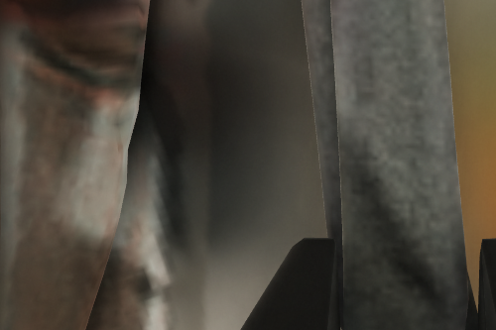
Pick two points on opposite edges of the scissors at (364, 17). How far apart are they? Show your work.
Actual size ≈ 1.1 cm
Opposite edges: (303, 24), (445, 10)
Size in the image = √((445 − 303)² + (24 − 10)²) = 143 px
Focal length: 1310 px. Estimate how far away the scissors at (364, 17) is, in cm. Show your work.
Depth = focal length × actual size ÷ size in the image = 1310 × 1.1 ÷ 143 = 10.1 cm
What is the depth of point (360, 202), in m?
0.105
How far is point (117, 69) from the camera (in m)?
0.144
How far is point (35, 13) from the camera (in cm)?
14.2
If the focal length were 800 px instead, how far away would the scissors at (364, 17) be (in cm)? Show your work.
Depth = focal length × actual size ÷ size in the image = 800 × 1.1 ÷ 143 = 6.2 cm
